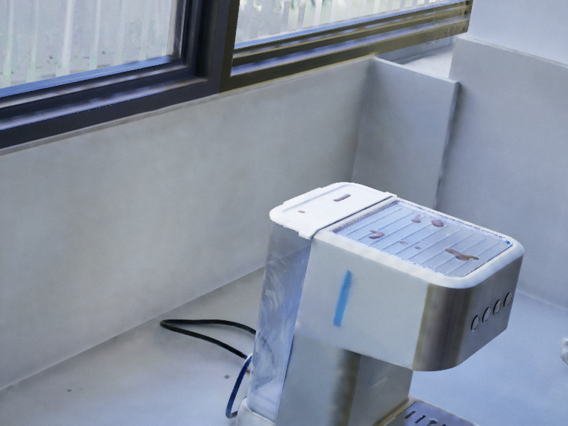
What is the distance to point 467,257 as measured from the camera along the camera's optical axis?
1275mm

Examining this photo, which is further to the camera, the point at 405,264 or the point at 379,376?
the point at 379,376

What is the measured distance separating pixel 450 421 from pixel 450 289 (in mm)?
286

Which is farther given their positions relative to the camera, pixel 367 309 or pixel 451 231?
pixel 451 231

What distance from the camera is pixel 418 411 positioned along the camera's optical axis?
4.744 feet

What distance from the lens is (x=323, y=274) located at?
50.58 inches

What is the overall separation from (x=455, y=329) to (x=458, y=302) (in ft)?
0.105

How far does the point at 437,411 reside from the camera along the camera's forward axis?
1.451 m

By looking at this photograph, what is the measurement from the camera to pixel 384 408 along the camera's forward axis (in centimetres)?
141.3

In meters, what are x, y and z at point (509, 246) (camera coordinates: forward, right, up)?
(1.318, 0.249, -0.037)

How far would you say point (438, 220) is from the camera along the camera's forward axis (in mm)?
1368

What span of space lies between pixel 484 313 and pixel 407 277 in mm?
103

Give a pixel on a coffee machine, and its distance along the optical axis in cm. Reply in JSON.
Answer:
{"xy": [367, 288], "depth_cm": 125.7}

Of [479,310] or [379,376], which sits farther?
[379,376]

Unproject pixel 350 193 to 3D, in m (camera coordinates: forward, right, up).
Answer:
(1.411, 0.079, 0.023)

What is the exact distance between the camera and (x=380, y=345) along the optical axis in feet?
4.150

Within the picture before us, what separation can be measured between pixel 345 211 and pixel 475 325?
8.07 inches

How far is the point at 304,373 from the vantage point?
1332 millimetres
